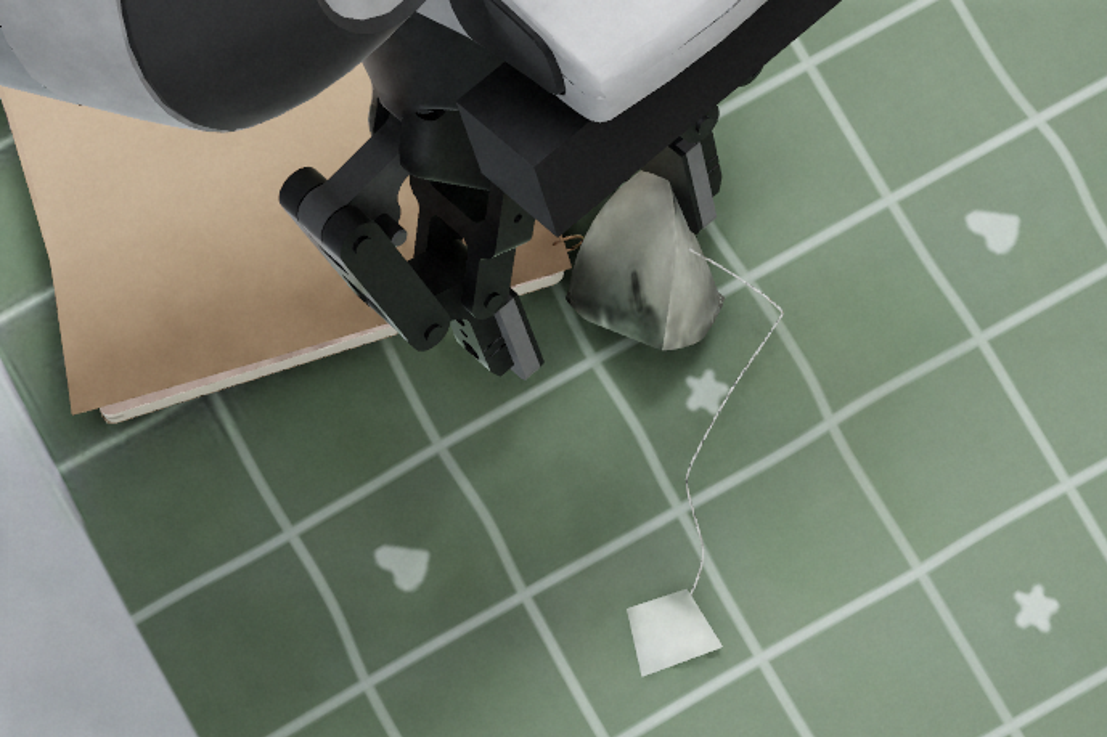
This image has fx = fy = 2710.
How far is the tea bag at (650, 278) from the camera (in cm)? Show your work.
Real size ≈ 3.8 cm
Opposite edges: (627, 337), (679, 206)
Apparent size = √((679 - 627)² + (337 - 206)²) = 141 px
Depth = focal length · real size / apparent size = 2710 · 3.8 / 141 = 73.0 cm
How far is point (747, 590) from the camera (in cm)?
73.2
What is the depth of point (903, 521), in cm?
73.6
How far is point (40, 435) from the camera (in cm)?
74.6
